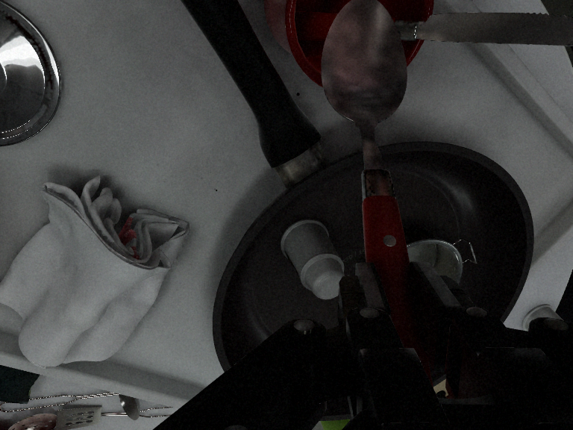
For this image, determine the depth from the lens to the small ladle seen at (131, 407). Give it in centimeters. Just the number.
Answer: 46.5
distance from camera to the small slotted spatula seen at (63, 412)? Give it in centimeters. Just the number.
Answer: 44.9
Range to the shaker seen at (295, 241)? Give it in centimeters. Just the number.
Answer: 39.3
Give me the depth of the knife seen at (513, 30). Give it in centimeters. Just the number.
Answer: 25.1
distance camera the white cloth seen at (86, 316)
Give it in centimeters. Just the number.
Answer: 31.7
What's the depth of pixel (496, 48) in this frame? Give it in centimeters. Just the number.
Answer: 35.1
